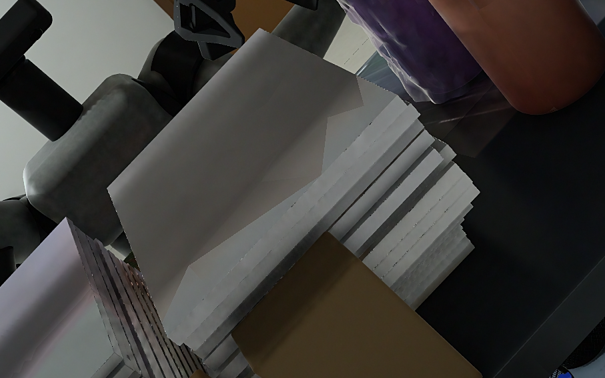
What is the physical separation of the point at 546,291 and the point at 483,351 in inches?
1.83

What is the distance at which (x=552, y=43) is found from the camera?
1.614 ft

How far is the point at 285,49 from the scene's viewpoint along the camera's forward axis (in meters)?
0.552

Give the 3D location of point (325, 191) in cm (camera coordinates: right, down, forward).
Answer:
(1.2, 0.1, 41.2)

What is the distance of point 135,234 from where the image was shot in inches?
20.46

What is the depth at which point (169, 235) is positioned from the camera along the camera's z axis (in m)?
0.484

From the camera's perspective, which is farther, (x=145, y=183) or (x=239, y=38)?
(x=239, y=38)

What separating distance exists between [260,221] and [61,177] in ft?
2.033

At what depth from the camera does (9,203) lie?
1.001m

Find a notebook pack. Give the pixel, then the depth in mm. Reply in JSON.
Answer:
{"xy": [285, 171], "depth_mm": 436}

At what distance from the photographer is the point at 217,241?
1.434 ft

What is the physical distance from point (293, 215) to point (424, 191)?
3.00 inches

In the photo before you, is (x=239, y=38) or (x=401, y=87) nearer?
(x=401, y=87)

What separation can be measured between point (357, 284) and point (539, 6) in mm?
214

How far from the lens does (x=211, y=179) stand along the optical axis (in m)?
0.495

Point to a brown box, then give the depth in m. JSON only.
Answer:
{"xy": [333, 332], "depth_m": 0.383}

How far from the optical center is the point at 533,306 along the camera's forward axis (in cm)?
43.6

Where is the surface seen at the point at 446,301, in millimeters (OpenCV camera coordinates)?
(85, 67, 483)

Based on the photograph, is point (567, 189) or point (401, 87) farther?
point (401, 87)
